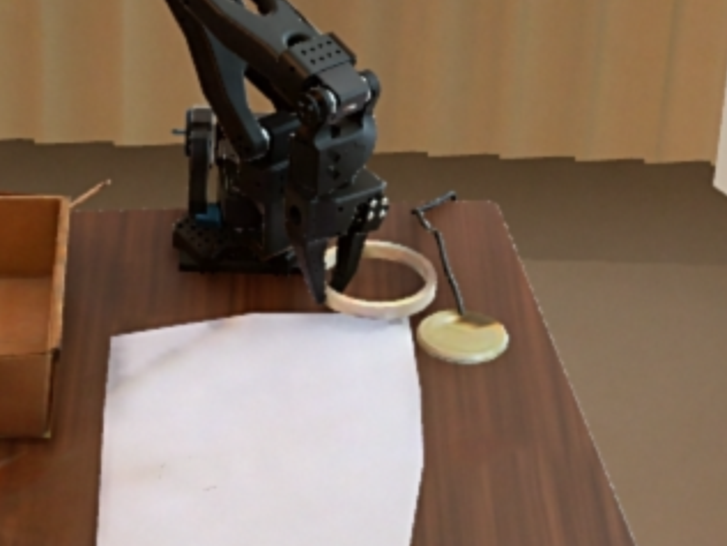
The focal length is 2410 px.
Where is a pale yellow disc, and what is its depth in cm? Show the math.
Pixel: (470, 335)
Edges: (416, 337), (507, 337)
Size in pixels = 507 - 416 = 91 px
Real size ≈ 6.6 cm
Depth = focal length * real size / size in pixels = 2410 * 6.6 / 91 = 174.8 cm
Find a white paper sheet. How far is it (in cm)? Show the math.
Pixel: (274, 445)
Edges: (101, 469), (420, 476)
Size in pixels = sqrt((420 - 101)^2 + (476 - 469)^2) = 319 px
Real size ≈ 21.0 cm
Depth = focal length * real size / size in pixels = 2410 * 21.0 / 319 = 158.7 cm
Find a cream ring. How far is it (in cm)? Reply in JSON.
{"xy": [403, 307], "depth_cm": 175.1}
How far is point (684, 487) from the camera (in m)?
2.906
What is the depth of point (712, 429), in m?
3.017
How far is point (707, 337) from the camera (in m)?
3.206
